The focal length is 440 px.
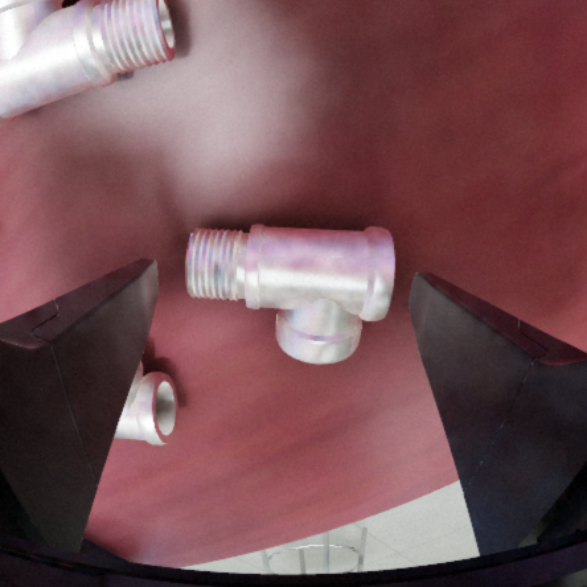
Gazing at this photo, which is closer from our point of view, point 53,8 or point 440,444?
point 53,8

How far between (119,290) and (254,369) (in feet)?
0.257

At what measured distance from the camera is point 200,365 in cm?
15.1

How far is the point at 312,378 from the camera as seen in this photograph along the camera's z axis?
0.156 metres

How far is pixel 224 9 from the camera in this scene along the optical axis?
9.2 cm

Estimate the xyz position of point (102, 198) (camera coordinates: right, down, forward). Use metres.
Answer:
(-0.056, -0.028, 0.117)

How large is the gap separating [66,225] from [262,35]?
8.1 cm

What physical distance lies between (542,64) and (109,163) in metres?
0.130

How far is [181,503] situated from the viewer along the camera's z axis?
0.201 meters

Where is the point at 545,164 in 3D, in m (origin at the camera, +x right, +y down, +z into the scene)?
(0.079, -0.039, 0.116)

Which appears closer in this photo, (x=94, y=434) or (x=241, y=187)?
(x=94, y=434)

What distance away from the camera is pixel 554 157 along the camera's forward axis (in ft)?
0.378

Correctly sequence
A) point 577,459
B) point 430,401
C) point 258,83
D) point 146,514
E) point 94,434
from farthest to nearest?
point 146,514
point 430,401
point 258,83
point 94,434
point 577,459

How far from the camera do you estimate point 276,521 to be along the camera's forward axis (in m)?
0.213

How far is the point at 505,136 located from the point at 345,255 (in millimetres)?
62

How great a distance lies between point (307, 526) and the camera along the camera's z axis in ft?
0.712

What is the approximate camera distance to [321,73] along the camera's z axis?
0.336ft
